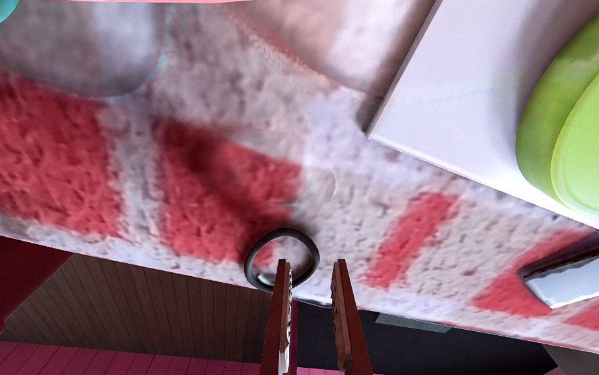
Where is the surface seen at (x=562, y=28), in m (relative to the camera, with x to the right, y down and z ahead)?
(0.080, -0.048, 0.071)

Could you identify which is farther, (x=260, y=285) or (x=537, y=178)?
(x=260, y=285)

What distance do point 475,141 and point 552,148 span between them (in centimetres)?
2.1

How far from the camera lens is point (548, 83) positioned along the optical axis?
0.248 feet

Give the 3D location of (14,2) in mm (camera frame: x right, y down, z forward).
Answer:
(-83, -54, 71)

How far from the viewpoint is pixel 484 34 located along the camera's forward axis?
0.237 feet

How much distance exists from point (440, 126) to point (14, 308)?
0.498 m

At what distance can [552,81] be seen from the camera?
75 millimetres

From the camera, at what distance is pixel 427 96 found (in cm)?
8.2

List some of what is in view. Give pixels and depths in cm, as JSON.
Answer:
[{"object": "dark grey hair tie", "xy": [311, 271], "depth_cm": 13.4}, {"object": "bow", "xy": [598, 281], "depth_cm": 13.5}]

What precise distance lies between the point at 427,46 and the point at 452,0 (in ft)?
0.040

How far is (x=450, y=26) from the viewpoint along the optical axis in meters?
0.071

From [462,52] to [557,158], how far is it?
0.048 metres

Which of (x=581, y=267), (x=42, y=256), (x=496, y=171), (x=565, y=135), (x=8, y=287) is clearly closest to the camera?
(x=565, y=135)

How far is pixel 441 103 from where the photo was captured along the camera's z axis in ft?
0.274

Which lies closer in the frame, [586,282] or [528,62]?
[528,62]

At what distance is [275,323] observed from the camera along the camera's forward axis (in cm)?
9.2

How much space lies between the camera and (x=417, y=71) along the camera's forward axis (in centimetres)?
7.8
